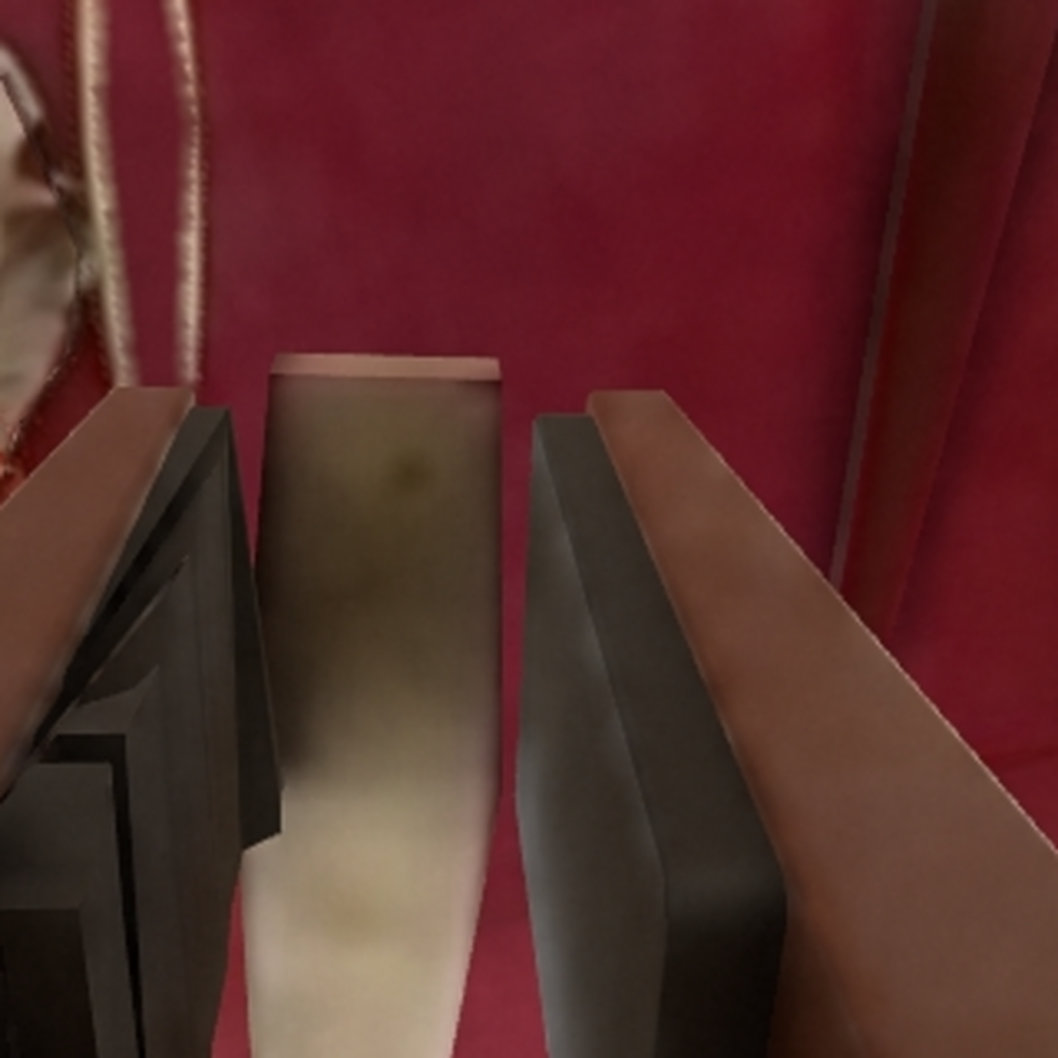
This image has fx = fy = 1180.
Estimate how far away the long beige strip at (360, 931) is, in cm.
7.7
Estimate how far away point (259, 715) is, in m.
0.066
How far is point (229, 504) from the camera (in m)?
0.061
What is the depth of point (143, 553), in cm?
4.7
